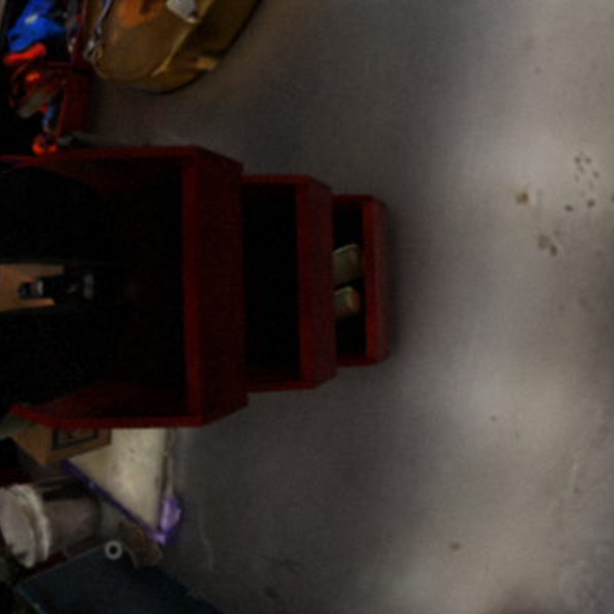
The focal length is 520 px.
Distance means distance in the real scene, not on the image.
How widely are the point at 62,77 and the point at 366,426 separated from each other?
17.63 inches

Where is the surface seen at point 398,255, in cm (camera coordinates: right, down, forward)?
(5.9, -3.4, 33.1)

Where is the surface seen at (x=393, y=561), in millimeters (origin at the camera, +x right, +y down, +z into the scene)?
(64, 185, 342)

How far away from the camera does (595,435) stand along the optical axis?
0.878 feet

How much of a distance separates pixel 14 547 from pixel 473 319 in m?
0.55

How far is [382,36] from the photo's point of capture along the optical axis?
1.066 feet

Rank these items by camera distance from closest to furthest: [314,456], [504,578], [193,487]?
[504,578] < [314,456] < [193,487]

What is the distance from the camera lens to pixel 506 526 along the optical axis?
0.30 meters

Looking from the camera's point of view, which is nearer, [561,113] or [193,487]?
[561,113]

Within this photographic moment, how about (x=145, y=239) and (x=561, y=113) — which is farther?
(x=561, y=113)

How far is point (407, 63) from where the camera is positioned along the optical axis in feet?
1.04

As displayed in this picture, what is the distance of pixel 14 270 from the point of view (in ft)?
1.38

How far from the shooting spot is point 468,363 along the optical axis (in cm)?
30.9

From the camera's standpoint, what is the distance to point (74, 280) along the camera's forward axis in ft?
0.57

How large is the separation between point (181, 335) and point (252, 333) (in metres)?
0.08

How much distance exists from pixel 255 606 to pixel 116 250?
14.93 inches

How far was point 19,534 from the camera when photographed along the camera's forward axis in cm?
50.1
